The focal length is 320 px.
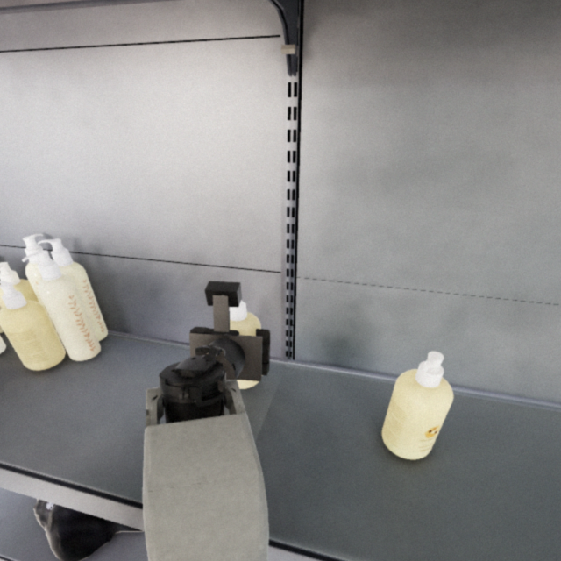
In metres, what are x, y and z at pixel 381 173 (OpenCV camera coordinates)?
(0.137, -0.134, 0.479)

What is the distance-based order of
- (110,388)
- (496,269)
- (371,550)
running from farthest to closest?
1. (110,388)
2. (496,269)
3. (371,550)

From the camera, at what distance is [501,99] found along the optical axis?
1.382 feet

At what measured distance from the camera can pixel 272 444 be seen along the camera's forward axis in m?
0.449

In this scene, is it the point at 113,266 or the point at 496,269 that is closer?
the point at 496,269

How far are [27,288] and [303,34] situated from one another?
64.5 centimetres

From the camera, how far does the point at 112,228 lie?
62.1 cm

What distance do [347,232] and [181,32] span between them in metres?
0.329

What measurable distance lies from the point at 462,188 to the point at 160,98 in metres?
0.431

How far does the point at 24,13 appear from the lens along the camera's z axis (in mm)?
521

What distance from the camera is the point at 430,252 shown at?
1.635ft

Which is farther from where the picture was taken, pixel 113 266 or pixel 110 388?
pixel 113 266

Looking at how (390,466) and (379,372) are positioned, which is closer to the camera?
(390,466)

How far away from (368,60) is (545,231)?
0.312 m

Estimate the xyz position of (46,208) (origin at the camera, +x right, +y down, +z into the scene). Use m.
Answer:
(-0.433, -0.120, 0.639)

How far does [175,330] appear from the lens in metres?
0.684

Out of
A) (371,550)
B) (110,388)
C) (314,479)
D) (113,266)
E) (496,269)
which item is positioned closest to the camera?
(371,550)

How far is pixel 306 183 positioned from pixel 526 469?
51.3 cm

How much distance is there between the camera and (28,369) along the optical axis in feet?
1.983

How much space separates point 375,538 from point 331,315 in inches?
13.52

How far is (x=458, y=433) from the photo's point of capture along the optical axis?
1.540 ft

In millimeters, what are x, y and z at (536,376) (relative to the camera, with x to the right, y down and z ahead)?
(432, 169, 525)

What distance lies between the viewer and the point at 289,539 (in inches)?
12.88
